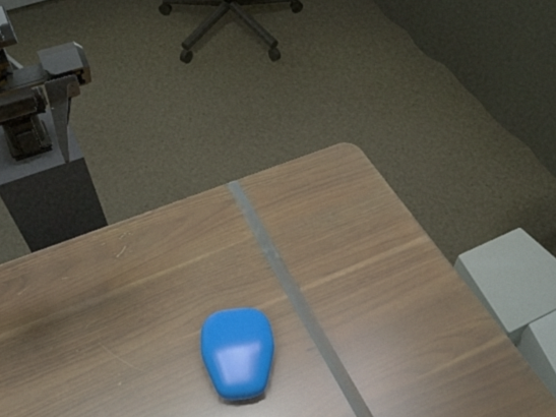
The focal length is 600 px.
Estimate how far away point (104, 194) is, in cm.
204.3
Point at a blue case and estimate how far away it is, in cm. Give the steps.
Pixel: (242, 347)
Endpoints: (237, 308), (237, 399)
Size in the image = 399 − 308 = 91 px
Real size ≈ 11.4 cm
Depth = focal length × real size / size in the image = 600 × 11.4 / 91 = 75.2 cm
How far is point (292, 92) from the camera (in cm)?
237.4
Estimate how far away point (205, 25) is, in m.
2.47
